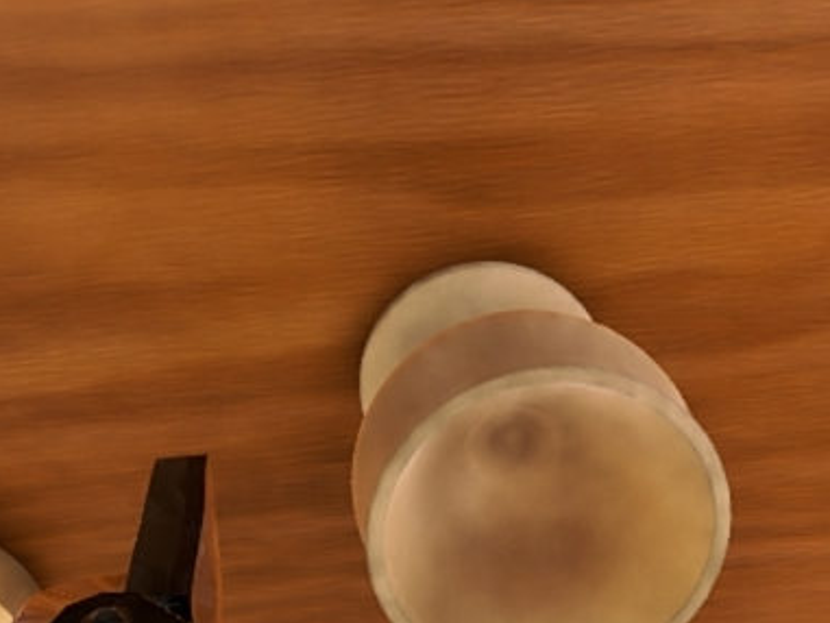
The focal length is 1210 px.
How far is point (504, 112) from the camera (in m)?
0.190
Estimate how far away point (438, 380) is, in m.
0.152
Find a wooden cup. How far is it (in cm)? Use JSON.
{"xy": [532, 554], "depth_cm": 17.6}
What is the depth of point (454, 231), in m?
0.197
